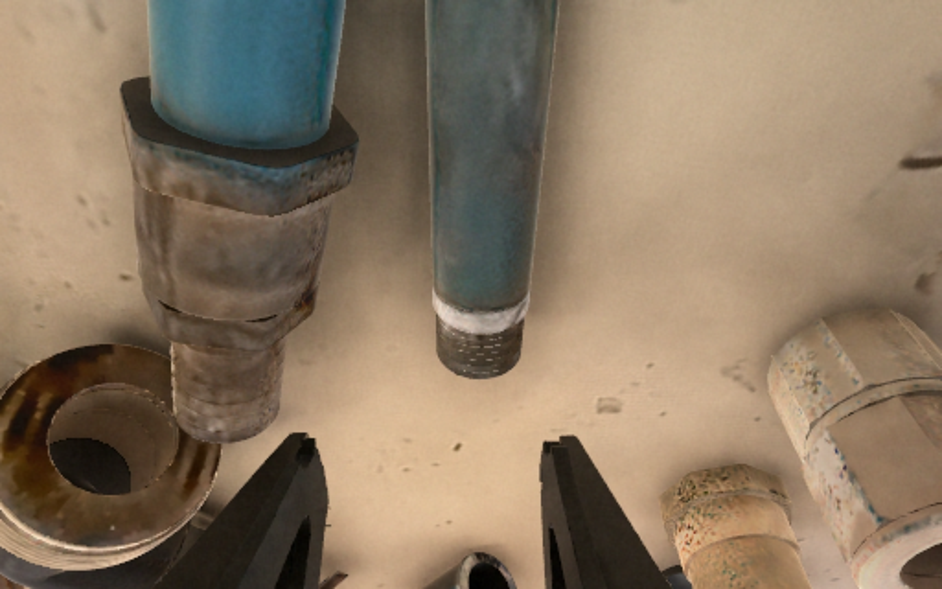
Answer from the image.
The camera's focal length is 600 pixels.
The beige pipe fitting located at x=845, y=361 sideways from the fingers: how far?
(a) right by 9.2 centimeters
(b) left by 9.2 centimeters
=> (a)
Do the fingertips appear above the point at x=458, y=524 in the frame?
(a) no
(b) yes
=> (b)
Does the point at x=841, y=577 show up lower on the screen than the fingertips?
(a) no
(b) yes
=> (b)
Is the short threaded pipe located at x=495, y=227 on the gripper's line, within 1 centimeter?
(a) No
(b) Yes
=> (a)
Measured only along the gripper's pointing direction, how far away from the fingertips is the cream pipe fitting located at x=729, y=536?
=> 2.8 centimeters.
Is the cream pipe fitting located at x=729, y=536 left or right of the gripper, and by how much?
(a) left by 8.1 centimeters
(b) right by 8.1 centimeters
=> (b)
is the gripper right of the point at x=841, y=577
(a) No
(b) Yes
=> (a)
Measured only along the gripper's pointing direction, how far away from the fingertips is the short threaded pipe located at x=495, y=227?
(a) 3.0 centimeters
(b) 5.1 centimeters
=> (a)
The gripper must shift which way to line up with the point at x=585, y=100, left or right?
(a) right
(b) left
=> (a)
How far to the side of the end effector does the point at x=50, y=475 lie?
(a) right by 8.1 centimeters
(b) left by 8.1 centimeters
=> (b)
